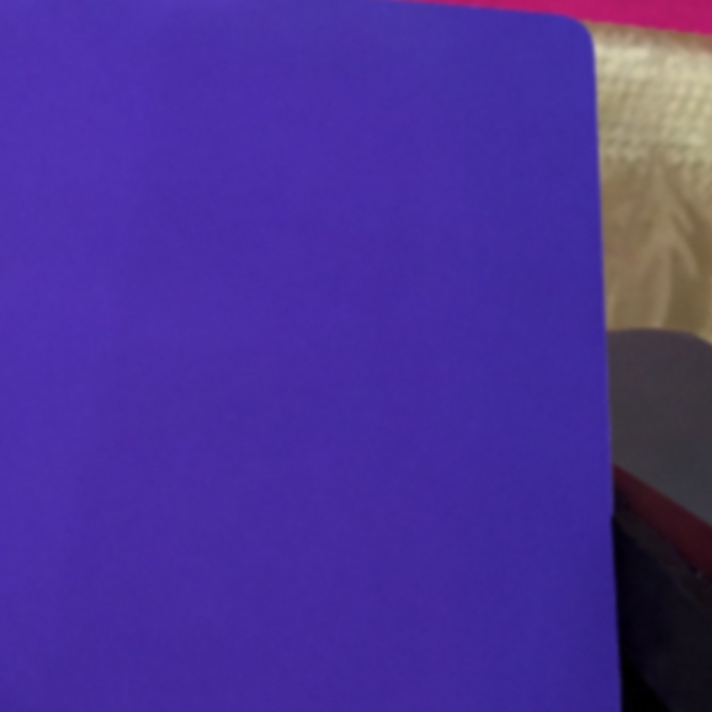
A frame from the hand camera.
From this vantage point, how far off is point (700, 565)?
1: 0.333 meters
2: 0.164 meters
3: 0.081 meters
3
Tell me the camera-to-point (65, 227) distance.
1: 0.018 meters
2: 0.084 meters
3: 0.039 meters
2
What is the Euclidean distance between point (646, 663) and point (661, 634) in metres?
0.004 meters.
